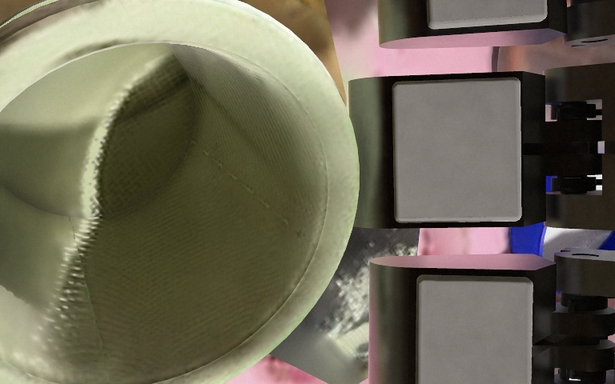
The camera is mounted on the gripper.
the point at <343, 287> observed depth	24.0 centimeters.
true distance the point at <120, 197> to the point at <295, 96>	7.2 centimeters.
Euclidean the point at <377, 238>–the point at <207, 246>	10.1 centimeters.
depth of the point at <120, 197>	16.6 centimeters.
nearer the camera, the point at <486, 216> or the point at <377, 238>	The point at <486, 216>.
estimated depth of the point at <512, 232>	27.3 centimeters.
